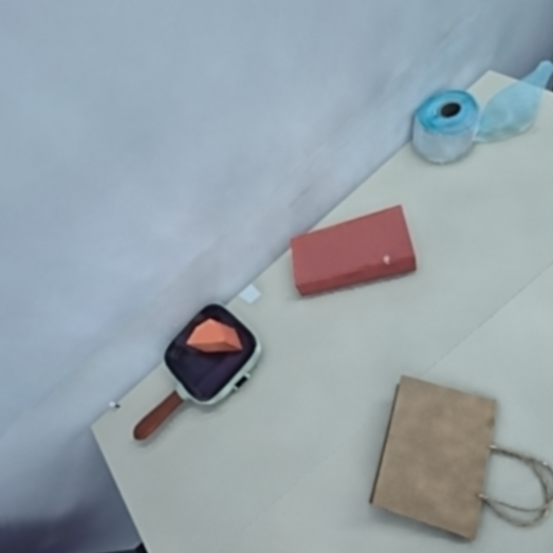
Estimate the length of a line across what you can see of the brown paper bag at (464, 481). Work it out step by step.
Actual size ≈ 20.7 cm
Endpoints: (451, 532), (488, 398)
Size in pixels = √((488 - 451)² + (532 - 398)²) = 139 px
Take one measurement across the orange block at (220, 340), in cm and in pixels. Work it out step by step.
Actual size ≈ 10.4 cm
Endpoints: (194, 330), (242, 349)
Size in pixels = √((242 - 194)² + (349 - 330)²) = 52 px
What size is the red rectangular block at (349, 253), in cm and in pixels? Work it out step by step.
Actual size ≈ 23.0 cm
Endpoints: (292, 269), (410, 237)
Size in pixels = √((410 - 292)² + (269 - 237)²) = 122 px
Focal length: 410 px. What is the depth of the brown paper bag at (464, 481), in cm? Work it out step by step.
Depth = focal length × actual size / size in pixels = 410 × 20.7 / 139 = 61.1 cm
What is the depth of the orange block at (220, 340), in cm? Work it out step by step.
Depth = focal length × actual size / size in pixels = 410 × 10.4 / 52 = 82.0 cm
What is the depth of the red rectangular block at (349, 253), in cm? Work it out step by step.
Depth = focal length × actual size / size in pixels = 410 × 23.0 / 122 = 77.3 cm
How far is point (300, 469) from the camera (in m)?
0.72
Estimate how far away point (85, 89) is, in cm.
49.6
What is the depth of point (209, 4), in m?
0.51
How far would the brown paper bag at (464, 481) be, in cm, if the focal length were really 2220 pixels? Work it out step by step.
Depth = focal length × actual size / size in pixels = 2220 × 20.7 / 139 = 330.6 cm
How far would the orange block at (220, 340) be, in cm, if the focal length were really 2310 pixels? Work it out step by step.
Depth = focal length × actual size / size in pixels = 2310 × 10.4 / 52 = 462.0 cm
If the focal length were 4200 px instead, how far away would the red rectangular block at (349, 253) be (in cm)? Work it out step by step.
Depth = focal length × actual size / size in pixels = 4200 × 23.0 / 122 = 791.8 cm
